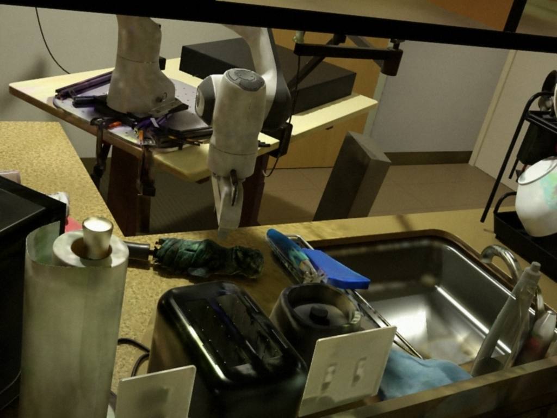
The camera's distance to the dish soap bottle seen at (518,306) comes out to 3.5 ft.
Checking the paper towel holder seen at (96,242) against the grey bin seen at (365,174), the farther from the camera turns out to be the grey bin.
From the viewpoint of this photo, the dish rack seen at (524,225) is 5.3 ft away.
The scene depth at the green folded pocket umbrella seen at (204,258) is 4.1 ft.
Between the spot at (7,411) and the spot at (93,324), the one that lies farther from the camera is the spot at (7,411).
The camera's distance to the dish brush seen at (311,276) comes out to 4.2 ft.
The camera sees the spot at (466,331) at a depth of 5.2 ft.
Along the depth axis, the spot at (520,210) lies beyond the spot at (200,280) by 1.1 ft.
